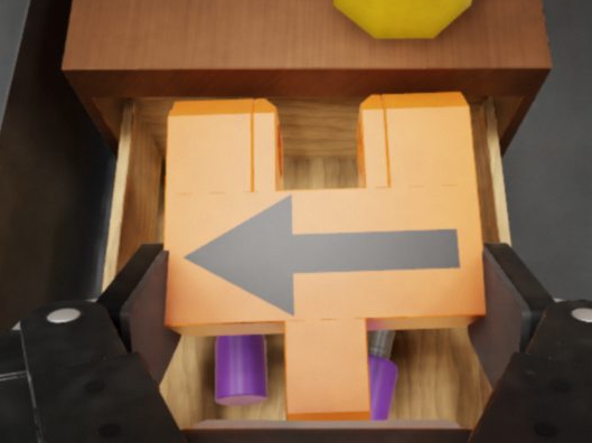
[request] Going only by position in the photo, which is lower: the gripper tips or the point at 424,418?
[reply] the point at 424,418
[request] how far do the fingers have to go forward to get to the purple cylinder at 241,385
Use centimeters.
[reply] 1.5 cm
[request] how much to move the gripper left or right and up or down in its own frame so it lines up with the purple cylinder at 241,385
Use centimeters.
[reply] 2.2 cm to the left / 3.6 cm down
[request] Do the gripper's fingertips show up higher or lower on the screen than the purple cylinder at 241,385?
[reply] higher
